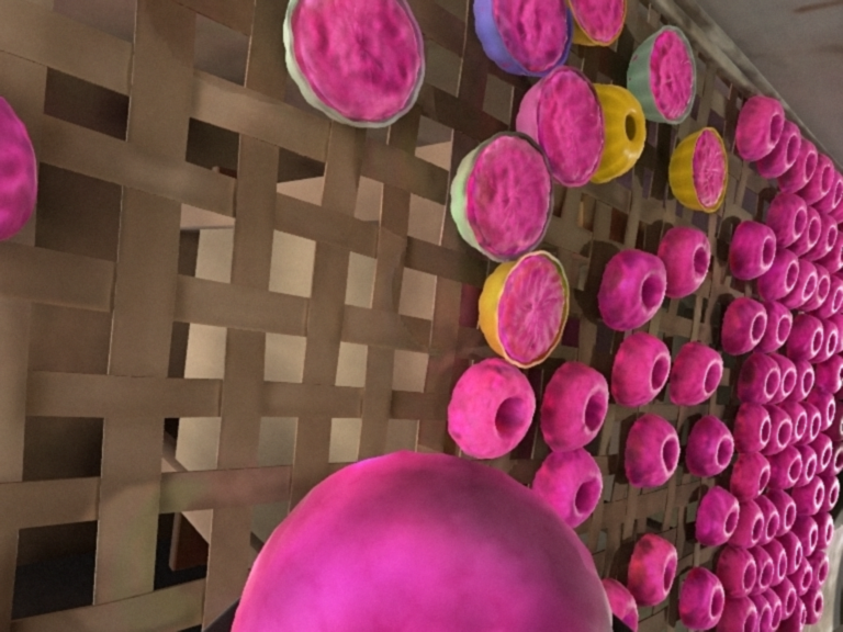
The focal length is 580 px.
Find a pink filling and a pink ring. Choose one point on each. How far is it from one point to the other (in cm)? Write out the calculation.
Pink filling: pixel (534, 278), depth ≈ 31.3 cm
Pink ring: pixel (636, 302), depth ≈ 39.1 cm
Difference across the image ≈ 8.5 cm
Depth difference = 39.1 − 31.3 = 7.8 cm
Straight-line distance = √(difference across the image² + depth difference²) = √(8.5² + 7.8²) = 11.5 cm
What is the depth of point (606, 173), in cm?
37.1
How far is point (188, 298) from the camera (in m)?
0.23
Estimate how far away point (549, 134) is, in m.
0.31
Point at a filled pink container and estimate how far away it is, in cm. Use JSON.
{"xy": [525, 123], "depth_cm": 31.2}
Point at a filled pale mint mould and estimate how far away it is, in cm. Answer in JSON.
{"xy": [405, 7], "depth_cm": 24.8}
